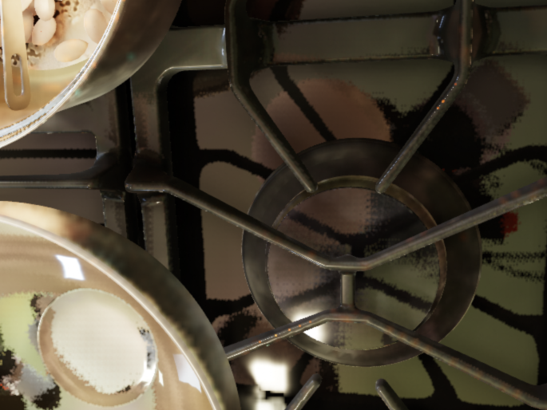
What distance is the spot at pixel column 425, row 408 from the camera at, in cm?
39.0 cm.
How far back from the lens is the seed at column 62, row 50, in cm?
32.3 cm.
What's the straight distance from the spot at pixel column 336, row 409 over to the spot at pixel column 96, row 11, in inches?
9.9 in.
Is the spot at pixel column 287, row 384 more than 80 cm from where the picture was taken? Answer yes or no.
No.
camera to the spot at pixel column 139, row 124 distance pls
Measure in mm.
360 mm.
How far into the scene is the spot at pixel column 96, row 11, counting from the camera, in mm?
315 mm.
